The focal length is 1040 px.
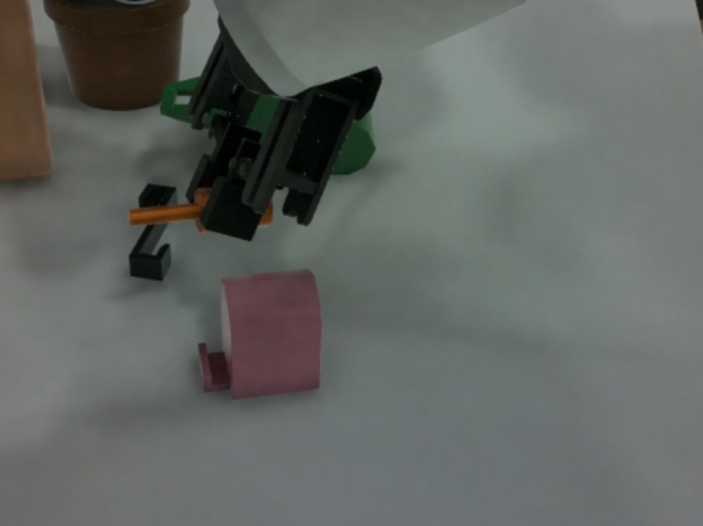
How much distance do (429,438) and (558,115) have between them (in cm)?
22.5

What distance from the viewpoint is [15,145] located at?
426 millimetres

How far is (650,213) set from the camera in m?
0.440

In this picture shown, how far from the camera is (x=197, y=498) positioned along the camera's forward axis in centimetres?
31.0

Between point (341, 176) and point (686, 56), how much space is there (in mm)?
228

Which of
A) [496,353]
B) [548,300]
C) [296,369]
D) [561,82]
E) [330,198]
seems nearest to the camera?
[296,369]

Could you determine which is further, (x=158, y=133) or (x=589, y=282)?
(x=158, y=133)

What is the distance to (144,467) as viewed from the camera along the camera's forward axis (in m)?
0.319

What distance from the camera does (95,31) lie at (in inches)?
17.88

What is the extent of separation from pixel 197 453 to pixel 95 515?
3.6cm

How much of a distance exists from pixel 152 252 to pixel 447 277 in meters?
0.114

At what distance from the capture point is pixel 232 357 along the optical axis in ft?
1.083

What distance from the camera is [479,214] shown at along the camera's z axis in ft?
1.422

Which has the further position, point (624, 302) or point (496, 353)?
point (624, 302)

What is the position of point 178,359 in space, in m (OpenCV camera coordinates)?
(-0.059, 0.033, 0.357)

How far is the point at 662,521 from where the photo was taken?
31.2 centimetres

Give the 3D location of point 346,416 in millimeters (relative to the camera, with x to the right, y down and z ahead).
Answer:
(-2, 50, 339)
